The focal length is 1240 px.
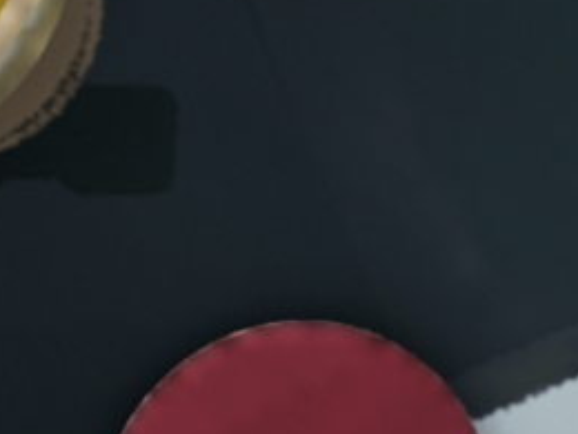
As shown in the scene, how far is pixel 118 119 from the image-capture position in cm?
26.9

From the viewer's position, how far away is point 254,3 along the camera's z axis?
0.271 meters

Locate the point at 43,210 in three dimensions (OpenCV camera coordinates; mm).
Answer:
(-52, -2, 267)

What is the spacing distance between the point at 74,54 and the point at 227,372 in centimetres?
7.6

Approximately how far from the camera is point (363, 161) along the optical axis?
27.7 cm

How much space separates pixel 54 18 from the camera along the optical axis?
0.209 m

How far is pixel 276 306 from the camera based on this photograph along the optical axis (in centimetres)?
27.6

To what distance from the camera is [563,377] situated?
0.287m

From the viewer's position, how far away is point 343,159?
276mm

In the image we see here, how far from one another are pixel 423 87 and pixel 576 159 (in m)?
0.040

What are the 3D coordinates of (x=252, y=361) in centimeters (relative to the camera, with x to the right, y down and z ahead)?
(-0.8, 3.1, 27.1)

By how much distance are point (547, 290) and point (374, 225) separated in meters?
0.044

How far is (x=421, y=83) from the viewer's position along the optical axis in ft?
0.911

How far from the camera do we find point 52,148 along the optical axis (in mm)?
267

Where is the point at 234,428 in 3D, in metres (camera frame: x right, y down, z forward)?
(-0.012, 0.045, 0.272)
